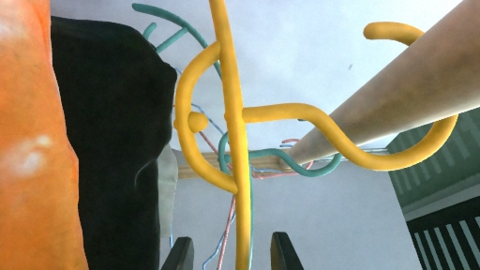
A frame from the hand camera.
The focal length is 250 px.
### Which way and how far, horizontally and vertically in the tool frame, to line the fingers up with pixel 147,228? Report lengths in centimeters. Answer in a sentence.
Aligning the claw with pixel 147,228 in gripper coordinates takes 6.9 cm left and 4.2 cm down.

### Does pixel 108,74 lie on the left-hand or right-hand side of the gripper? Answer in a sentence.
Horizontally, pixel 108,74 is offset from the gripper to the left.

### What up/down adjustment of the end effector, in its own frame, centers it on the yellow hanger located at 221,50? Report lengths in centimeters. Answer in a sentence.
The TCP, moving up or down in the end effector's frame to center on the yellow hanger located at 221,50, needs to go 9.0 cm up.

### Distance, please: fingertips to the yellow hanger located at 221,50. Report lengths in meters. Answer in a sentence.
The distance from the fingertips to the yellow hanger located at 221,50 is 0.091 m.

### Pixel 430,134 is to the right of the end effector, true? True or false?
true

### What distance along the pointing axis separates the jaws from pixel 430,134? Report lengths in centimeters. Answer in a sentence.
Along the gripper's pointing direction, pixel 430,134 lies ahead of the fingertips by 0.7 cm.

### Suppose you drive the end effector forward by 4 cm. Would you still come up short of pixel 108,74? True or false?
true

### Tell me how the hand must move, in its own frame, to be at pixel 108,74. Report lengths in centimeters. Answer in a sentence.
The TCP reaches pixel 108,74 after a tool-frame translation of 9.6 cm left, 6.9 cm up and 10.2 cm forward.

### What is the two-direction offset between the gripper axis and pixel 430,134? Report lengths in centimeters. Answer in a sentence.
In the gripper's own frame, pointing the fingers straight at pixel 430,134 calls for a shift of 8.0 cm right and 5.7 cm up.

